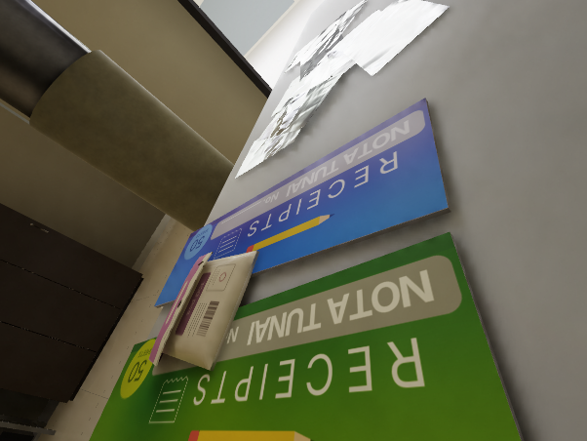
I'm trying to figure out if the foil bag at (373, 50) or the spot at pixel (100, 140) is closer to the camera. Which?
a. the foil bag at (373, 50)
b. the spot at pixel (100, 140)
-> a
I'm trying to figure out if the foil sachet at (250, 162) or the spot at pixel (245, 274) is closer to the camera. Which?
a. the spot at pixel (245, 274)
b. the foil sachet at (250, 162)
-> a
I'm trying to figure out if the spot at pixel (361, 51) or the spot at pixel (176, 150) is closer to the camera. Which?
a. the spot at pixel (361, 51)
b. the spot at pixel (176, 150)
-> a
I'm trying to figure out if the spot at pixel (431, 232) or the spot at pixel (333, 221) is closer to the camera. Which?
a. the spot at pixel (333, 221)
b. the spot at pixel (431, 232)
-> b
Is the gap between the camera and the spot at pixel (66, 71) smaller than 80 cm?
a. Yes
b. No
-> a
What distance is there between the spot at pixel (66, 71) and the foil sachet at (250, 162)?
a. 52.8 cm
b. 27.8 cm
-> b
how far between the spot at pixel (245, 274) and the foil bag at (373, 50)
a. 14.2 cm
b. 25.2 cm
-> b
Using depth, how far is the spot at pixel (100, 140) from the spot at pixel (361, 51)?
a. 37.8 cm
b. 11.0 cm
c. 70.2 cm
d. 20.4 cm
-> a
